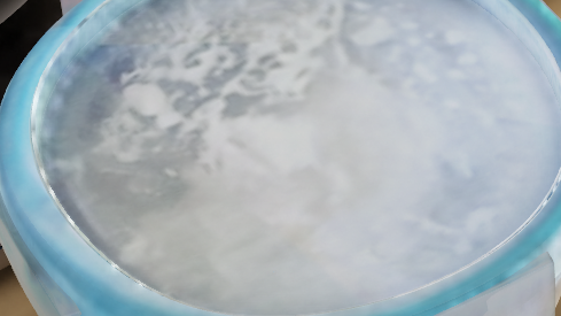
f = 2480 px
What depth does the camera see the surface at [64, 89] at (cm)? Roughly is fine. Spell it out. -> sixty-eight centimetres
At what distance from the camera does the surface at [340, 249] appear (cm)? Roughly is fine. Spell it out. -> sixty-four centimetres
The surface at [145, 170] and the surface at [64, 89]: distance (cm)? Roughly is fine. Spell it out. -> four centimetres
